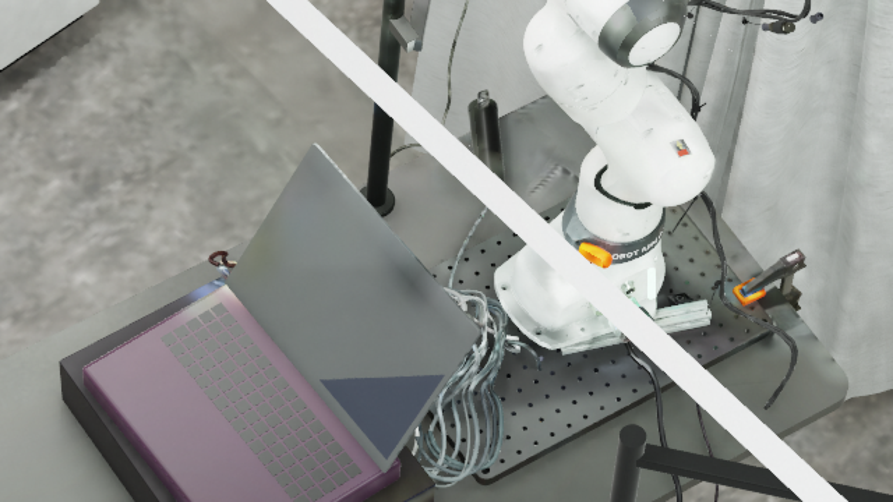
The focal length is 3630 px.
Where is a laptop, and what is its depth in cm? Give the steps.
Location: (216, 374)
Edge pixels: (169, 492), (414, 253)
Span in pixels = √((414 − 169)² + (492 − 253)²) = 342 px
Real span ≈ 41.5 cm
Depth = focal length × real span ÷ span in pixels = 3630 × 41.5 ÷ 342 = 440.5 cm
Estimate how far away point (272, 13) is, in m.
6.03
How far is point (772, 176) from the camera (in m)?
5.07
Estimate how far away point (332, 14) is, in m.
6.04
